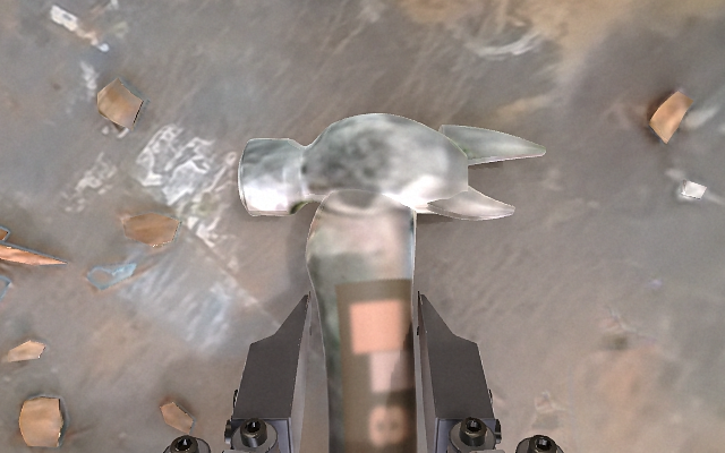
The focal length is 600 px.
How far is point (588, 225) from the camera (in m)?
0.22
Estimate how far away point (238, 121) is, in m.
0.22
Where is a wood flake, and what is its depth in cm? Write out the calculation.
Location: (24, 348)
Opposite edges: (8, 352), (45, 348)
Size in pixels = sqrt((45 - 8)^2 + (352 - 348)^2) = 37 px
Physical size ≈ 1.3 cm
Depth = focal length * physical size / size in pixels = 600 * 1.3 / 37 = 21.1 cm
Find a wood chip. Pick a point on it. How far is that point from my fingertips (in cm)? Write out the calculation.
Where the fingertips would meet: at (362, 295), depth ≈ 18.4 cm
Wood chip: at (40, 424), depth ≈ 21.0 cm
Forward = object depth - fingertip depth = 21.0 - 18.4 = 2.6 cm
Right of the fingertips ≈ -11.3 cm
Down from the fingertips ≈ 4.8 cm
Distance = sqrt(forward^2 + right^2 + down^2) = sqrt(2.6^2 + (-11.3)^2 + 4.8^2) = 12.5 cm
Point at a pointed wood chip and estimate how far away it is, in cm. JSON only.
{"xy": [41, 259], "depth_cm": 21.3}
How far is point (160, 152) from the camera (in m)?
0.22
